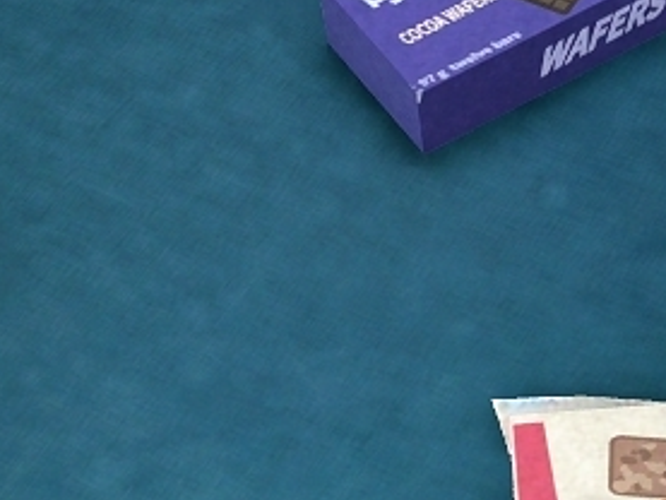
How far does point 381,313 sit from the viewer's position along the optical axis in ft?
4.186

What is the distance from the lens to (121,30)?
140.3 cm

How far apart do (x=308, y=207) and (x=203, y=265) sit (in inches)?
2.38

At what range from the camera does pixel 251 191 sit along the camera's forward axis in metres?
1.329

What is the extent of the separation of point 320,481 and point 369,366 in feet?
0.217

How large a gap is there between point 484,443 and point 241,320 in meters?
0.137

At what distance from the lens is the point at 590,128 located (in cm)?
133.2

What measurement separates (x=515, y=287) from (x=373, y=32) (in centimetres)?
14.8

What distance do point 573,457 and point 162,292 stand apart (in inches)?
9.50

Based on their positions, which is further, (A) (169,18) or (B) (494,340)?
(A) (169,18)

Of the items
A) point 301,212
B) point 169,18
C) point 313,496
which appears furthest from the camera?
point 169,18

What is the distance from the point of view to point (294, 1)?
1403 mm

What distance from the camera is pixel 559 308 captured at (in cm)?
126.7

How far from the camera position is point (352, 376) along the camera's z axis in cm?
125.6

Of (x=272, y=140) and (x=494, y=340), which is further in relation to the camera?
(x=272, y=140)

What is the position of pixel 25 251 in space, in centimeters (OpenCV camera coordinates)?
(-15.1, 0.1, 132.0)

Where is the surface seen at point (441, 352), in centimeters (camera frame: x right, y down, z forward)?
(5.1, 4.8, 125.9)

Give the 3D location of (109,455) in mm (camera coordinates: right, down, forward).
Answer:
(-103, 95, 1242)

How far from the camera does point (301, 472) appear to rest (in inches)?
48.28

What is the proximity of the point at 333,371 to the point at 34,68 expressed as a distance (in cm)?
25.4

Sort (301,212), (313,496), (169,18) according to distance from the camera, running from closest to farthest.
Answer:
1. (313,496)
2. (301,212)
3. (169,18)

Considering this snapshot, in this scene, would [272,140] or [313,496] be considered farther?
[272,140]

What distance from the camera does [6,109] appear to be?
54.24 inches
